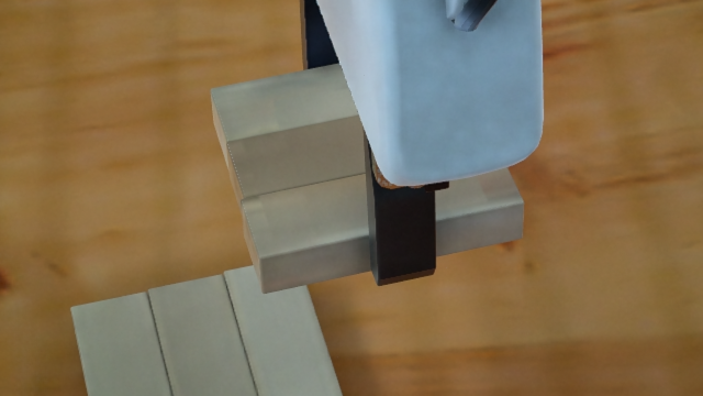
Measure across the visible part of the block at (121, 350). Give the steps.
Real span ≈ 2.4 cm
Edges: (80, 359), (159, 343)
Span in pixels = √((159 - 80)² + (359 - 343)²) = 81 px
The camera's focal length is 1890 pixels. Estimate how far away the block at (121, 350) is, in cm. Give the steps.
Depth = focal length · real span / span in pixels = 1890 · 2.4 / 81 = 56.0 cm
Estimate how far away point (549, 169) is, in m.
0.65
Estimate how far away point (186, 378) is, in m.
0.56
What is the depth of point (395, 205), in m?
0.49
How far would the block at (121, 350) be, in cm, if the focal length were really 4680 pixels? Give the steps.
Depth = focal length · real span / span in pixels = 4680 · 2.4 / 81 = 138.7 cm
